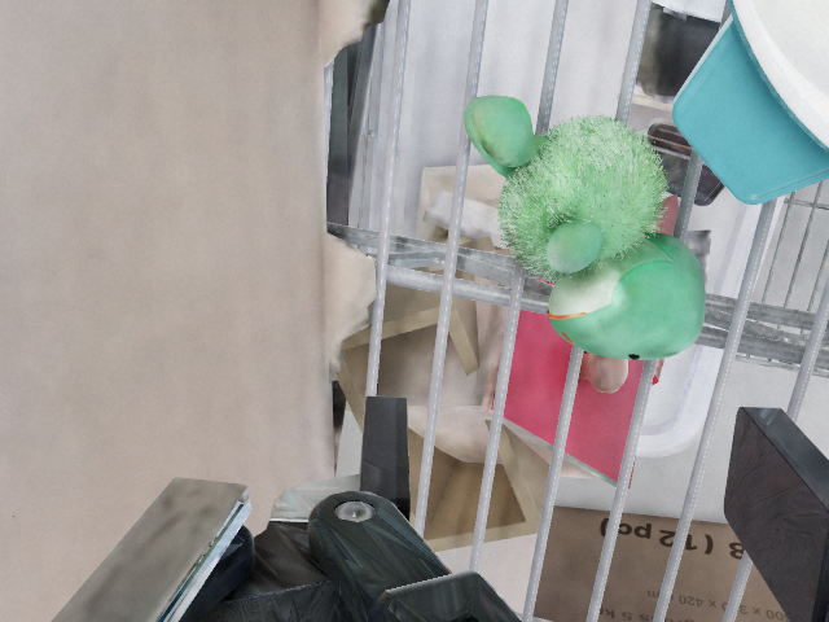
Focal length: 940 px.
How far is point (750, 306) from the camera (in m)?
0.28
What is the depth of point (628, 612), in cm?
97.5
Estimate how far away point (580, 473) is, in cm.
50.3
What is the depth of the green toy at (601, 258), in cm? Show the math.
Real size ≈ 6.1 cm
Opposite edges: (554, 125), (638, 360)
Size in the image = √((638 − 554)² + (360 − 125)²) = 250 px
Distance = focal length × real size ÷ size in the image = 940 × 6.1 ÷ 250 = 22.9 cm
